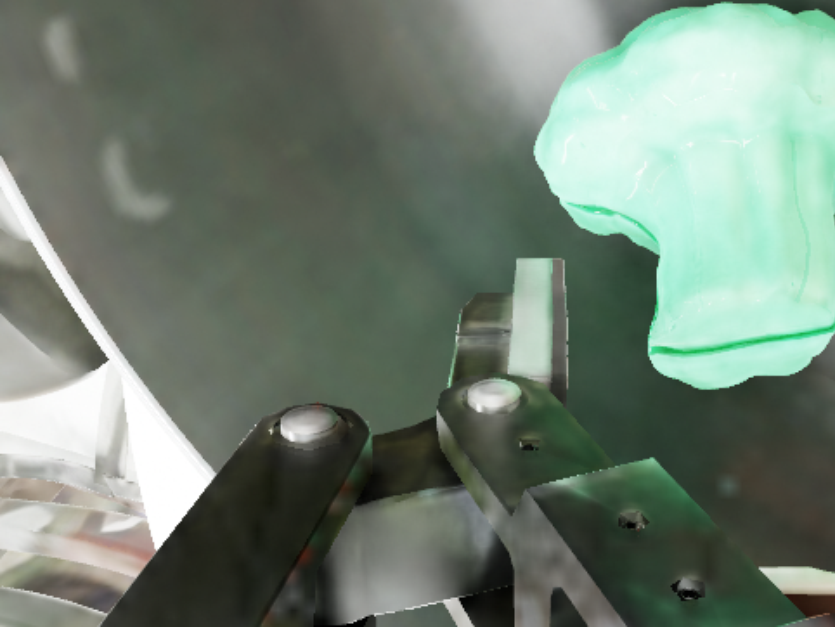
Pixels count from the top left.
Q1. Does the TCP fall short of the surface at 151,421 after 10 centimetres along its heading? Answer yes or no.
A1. Yes

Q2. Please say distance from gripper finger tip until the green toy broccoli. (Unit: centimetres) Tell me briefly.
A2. About 2.5 centimetres.

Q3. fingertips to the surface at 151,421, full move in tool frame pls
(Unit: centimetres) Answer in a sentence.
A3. Move the gripper 15.1 centimetres left, 11.6 centimetres down and 16.0 centimetres forward.

